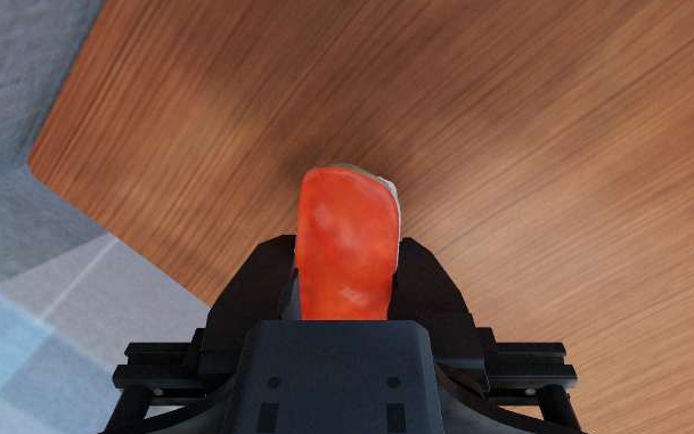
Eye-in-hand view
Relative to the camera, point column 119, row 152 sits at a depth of 17.7 cm.
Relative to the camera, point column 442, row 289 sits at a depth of 11.7 cm.
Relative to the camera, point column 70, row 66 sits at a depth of 17.1 cm.
